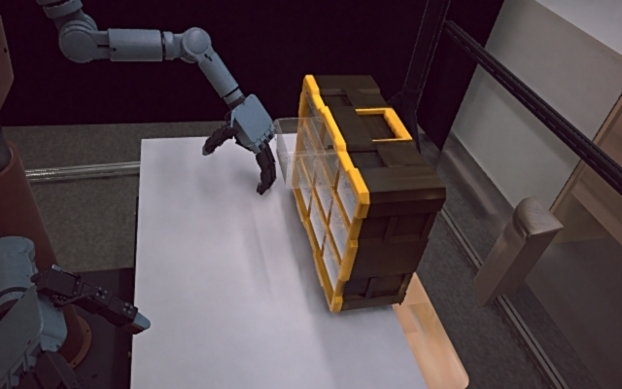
The spot at (374, 91) lies at roughly 96.9 cm from the camera.
Comparing how far the spot at (202, 23) and the spot at (480, 276) are from the camera, the nearer is the spot at (480, 276).
Straight-line distance, the spot at (215, 251) to the spot at (374, 91): 47.9 cm.
Relative to the camera, the spot at (259, 260) sits at a depth of 99.9 cm.
From the viewpoint of this photo, the spot at (411, 77) is 212.0 cm away.
Along the camera's viewing axis, the spot at (215, 251) is 100.2 cm out.
The distance from the spot at (202, 23) to the spot at (411, 77) is 97.9 cm.
